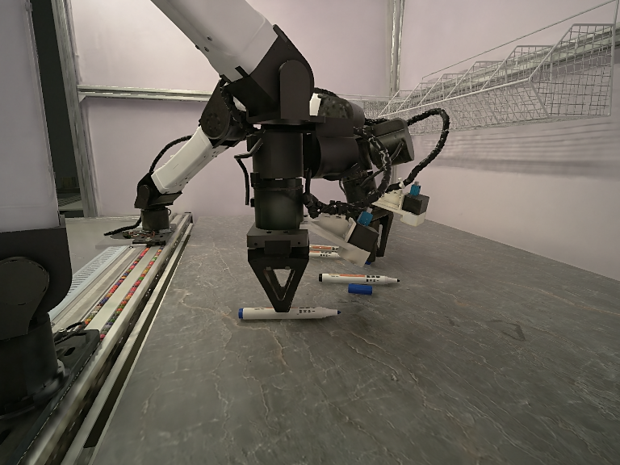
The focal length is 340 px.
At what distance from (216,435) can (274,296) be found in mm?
168

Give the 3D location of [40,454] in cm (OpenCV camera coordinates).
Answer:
(-18.9, 15.6, 24.1)

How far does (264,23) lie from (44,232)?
0.835 ft

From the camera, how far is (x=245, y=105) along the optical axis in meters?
0.384

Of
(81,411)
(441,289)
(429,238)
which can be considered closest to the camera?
(81,411)

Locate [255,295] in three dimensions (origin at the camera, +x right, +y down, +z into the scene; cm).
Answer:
(-7.9, 9.2, 49.7)

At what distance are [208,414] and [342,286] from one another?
0.968 ft

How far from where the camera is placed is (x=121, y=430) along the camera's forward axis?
25.5cm

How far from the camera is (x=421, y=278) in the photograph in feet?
1.847

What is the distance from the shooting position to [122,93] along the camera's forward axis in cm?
103.2

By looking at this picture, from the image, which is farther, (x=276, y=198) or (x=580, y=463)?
(x=276, y=198)

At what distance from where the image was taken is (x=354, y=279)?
0.536 m

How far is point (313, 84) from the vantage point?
1.179 ft

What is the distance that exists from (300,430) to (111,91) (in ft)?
3.686

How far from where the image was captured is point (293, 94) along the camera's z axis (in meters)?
0.342

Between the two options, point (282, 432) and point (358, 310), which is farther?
point (358, 310)

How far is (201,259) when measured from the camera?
2.191ft

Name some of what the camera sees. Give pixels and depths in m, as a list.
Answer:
- white pen (372, 278): 0.534 m
- white mesh basket (358, 103): 1.187 m
- white wire rack basket (567, 31): 0.499 m
